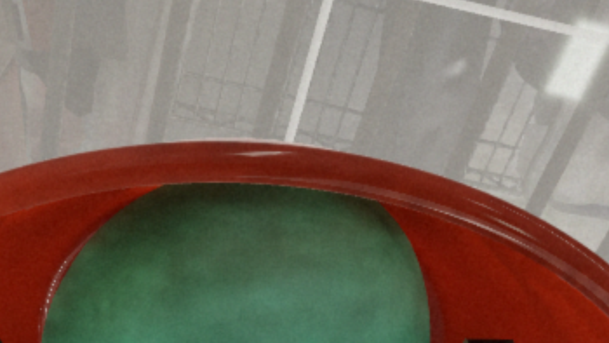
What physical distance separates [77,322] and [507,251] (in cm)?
7.2

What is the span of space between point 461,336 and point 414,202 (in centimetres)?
8.5

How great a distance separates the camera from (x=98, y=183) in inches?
3.95

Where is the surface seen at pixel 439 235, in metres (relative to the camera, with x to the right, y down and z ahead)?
(0.026, 0.012, 0.159)

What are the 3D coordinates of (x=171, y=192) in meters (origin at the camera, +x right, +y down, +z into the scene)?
(-0.021, 0.003, 0.131)

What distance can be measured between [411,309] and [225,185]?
34 millimetres

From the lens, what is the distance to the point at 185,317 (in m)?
0.113

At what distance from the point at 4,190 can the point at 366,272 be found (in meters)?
0.051

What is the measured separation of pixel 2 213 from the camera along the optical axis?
102 mm

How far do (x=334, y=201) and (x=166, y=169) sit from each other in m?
0.036

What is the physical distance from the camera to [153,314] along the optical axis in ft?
0.373

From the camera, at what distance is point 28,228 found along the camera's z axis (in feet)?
0.501

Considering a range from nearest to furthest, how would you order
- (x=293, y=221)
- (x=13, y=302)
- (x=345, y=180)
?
1. (x=345, y=180)
2. (x=293, y=221)
3. (x=13, y=302)

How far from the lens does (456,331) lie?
0.590 feet

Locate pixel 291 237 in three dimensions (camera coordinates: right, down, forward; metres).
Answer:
(-0.002, 0.009, 0.120)

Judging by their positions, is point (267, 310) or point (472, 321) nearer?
point (267, 310)

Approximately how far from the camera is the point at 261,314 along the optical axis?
11.3 centimetres

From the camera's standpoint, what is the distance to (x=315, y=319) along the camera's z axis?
115 mm

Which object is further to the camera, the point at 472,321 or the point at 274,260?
the point at 472,321

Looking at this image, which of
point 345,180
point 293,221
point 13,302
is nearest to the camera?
point 345,180

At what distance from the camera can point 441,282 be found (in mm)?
174

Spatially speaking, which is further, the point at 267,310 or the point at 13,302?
the point at 13,302
